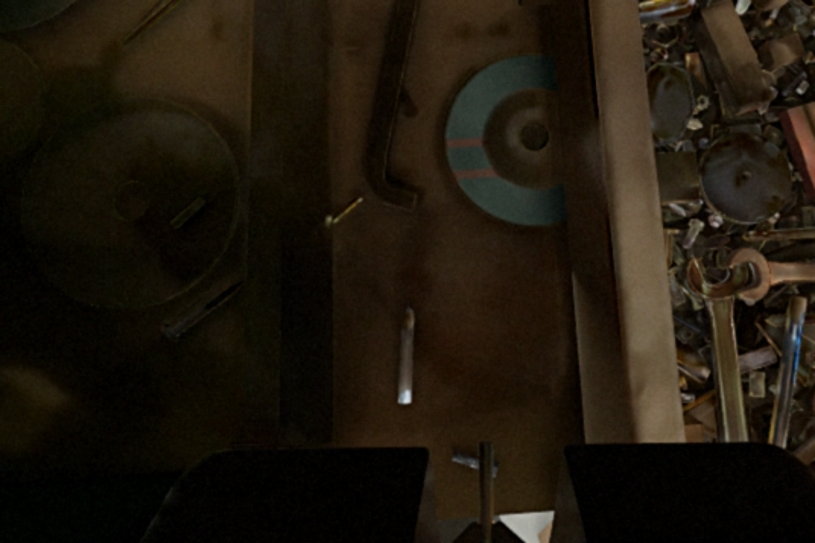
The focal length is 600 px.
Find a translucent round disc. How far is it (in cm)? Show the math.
Position in the image: (113, 142)
Edge pixels: (21, 202), (239, 202)
Size in pixels = 239 - 21 = 218 px
Real size ≈ 11.9 cm
Depth = focal length × real size / size in pixels = 600 × 11.9 / 218 = 32.8 cm
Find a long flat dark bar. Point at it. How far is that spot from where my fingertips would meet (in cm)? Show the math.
Where the fingertips would meet: pixel (485, 537), depth ≈ 14.6 cm
Long flat dark bar: pixel (282, 96), depth ≈ 34.1 cm
Forward = object depth - fingertip depth = 34.1 - 14.6 = 19.5 cm
Right of the fingertips ≈ -11.6 cm
Down from the fingertips ≈ -13.9 cm
Distance = √(forward² + right² + down²) = √(19.5² + (-11.6)² + (-13.9)²) = 26.6 cm
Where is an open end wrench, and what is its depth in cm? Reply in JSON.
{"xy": [719, 308], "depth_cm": 28.4}
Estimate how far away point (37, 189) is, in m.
0.329
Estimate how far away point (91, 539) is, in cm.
29.2
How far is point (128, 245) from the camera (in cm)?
32.5
